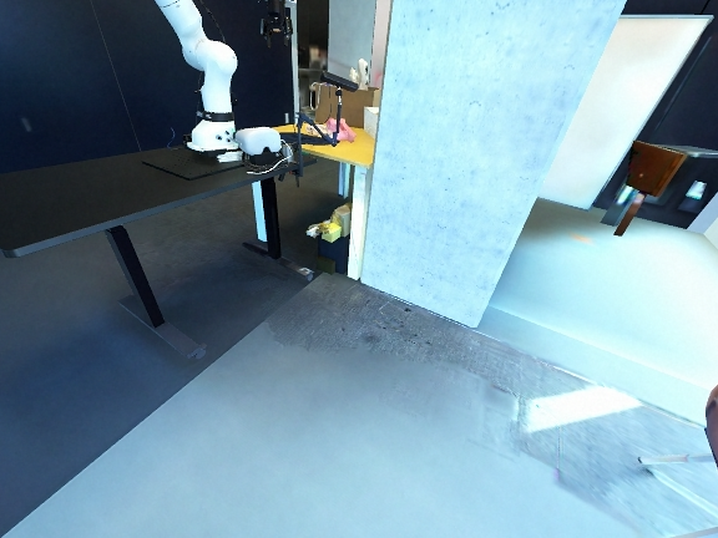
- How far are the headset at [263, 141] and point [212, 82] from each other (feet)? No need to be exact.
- 1 ft
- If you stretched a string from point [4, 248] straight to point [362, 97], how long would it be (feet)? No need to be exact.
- 7 ft
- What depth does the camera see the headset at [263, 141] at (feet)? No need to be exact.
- 4 ft
